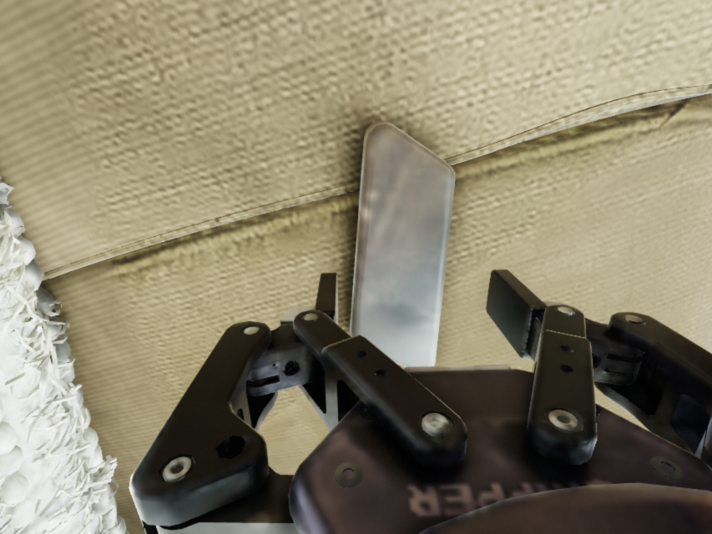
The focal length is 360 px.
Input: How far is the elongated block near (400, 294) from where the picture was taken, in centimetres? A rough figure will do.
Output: 19 centimetres
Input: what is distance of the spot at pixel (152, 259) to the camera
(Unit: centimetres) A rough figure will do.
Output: 19 centimetres
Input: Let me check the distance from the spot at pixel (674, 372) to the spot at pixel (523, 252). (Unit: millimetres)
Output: 105 millimetres
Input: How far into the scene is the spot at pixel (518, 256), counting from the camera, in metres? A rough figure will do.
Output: 0.20 metres
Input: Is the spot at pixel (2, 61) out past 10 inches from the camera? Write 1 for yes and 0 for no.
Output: 0
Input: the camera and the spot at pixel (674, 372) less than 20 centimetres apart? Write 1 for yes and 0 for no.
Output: 1
